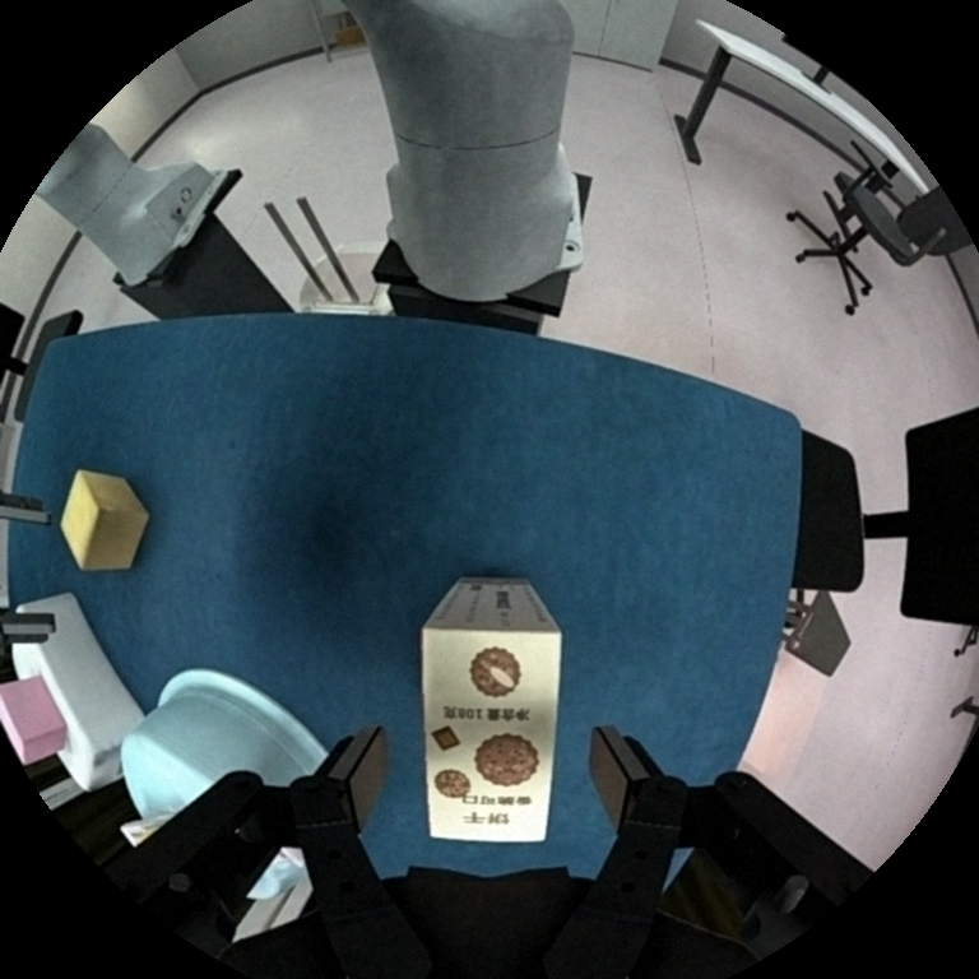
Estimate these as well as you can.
Question: how far from the yellow cube seen at (100, 538) are the gripper tips right now
[A] 60 inches
[B] 15 inches
[C] 121 inches
[D] 30 inches
Answer: [B]

Question: How far sideways must you move the gripper to be aligned with the spot at (181, 776)?
[A] left 9 inches
[B] right 9 inches
Answer: [A]

Question: How far apart sideways are the gripper tips and the spot at (453, 224), and in what direction?
[A] left 1 inch
[B] right 1 inch
Answer: [A]

